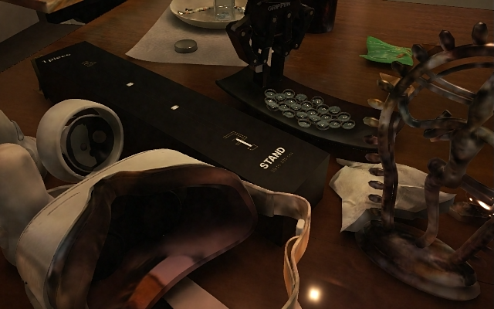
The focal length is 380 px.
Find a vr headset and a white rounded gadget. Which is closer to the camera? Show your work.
Vr headset: at (103, 264), depth: about 31.2 cm
White rounded gadget: at (89, 134), depth: about 44.6 cm
Comparison: 31.2 < 44.6
Closer to the camera: vr headset
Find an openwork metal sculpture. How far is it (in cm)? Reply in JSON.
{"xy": [417, 250], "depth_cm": 33.3}
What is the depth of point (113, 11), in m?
0.887
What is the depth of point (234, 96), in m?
0.534
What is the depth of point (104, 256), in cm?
31.1
